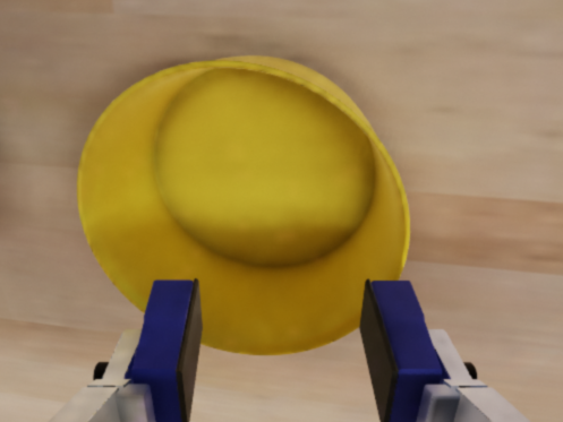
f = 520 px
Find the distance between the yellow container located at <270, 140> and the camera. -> 8.4 in.
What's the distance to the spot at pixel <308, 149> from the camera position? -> 8.4 in.
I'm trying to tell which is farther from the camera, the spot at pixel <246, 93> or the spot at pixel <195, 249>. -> The spot at pixel <195, 249>.
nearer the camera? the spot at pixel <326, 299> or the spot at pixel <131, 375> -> The spot at pixel <131, 375>.
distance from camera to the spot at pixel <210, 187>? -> 9.1 in.
